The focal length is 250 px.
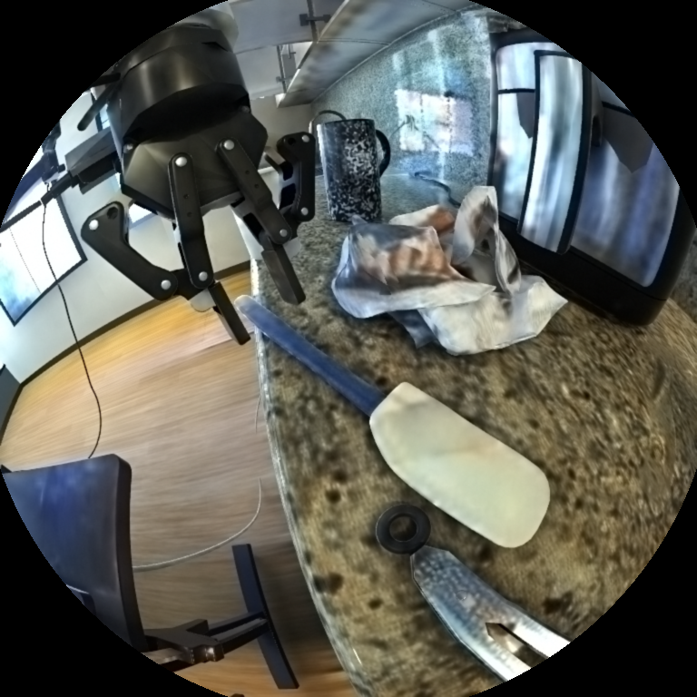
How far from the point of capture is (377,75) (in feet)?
2.034

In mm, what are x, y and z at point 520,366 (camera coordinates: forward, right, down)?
(138, 111, 11)

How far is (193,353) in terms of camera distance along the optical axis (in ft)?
4.944

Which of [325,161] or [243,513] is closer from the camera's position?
[325,161]

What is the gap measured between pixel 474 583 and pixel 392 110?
122.6 centimetres

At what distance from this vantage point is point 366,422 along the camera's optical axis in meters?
0.127

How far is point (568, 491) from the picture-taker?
0.259ft

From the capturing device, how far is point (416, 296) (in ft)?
0.444

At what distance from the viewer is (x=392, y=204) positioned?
0.419 m

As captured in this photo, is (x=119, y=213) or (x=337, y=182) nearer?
(x=119, y=213)

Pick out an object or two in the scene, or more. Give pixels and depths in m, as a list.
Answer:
- crumpled patterned cloth (411,259): 0.134 m
- black speckled mug (349,152): 0.272 m
- silicone scraper (460,449): 0.100 m

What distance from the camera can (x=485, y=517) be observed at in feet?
0.253

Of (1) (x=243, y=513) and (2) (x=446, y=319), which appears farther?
(1) (x=243, y=513)

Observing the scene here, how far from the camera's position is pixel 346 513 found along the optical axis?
95mm

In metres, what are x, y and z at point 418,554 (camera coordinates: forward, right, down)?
(0.068, 0.025, 0.075)

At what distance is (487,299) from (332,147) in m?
0.293

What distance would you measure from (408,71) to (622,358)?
1029 millimetres

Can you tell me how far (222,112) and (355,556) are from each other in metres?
0.216
